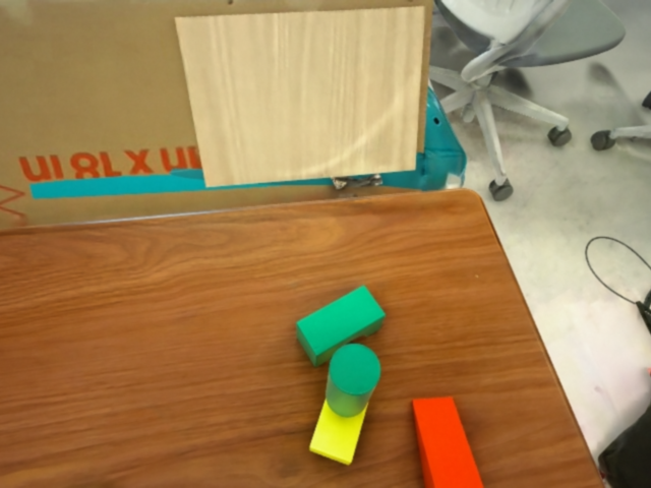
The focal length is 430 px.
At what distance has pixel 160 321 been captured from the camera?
340mm

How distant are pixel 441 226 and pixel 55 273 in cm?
33.2

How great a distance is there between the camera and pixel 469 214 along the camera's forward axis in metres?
0.408

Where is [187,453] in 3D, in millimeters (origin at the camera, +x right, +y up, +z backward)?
(-92, -140, -292)

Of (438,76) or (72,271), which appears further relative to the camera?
(438,76)

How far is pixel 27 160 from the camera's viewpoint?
40.5 cm

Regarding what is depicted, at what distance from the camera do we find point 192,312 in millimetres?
345

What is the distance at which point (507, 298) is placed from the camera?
1.190 feet

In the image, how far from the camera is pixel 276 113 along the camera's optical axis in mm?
413

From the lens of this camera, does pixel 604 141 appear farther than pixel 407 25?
Yes

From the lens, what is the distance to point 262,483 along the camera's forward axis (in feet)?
0.932

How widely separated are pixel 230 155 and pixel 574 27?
109.4cm

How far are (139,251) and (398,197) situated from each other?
23.6 cm

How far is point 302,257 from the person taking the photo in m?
0.375

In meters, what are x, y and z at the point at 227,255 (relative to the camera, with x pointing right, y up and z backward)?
(-0.084, -0.010, -0.374)

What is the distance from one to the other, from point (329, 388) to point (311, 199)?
0.234 meters
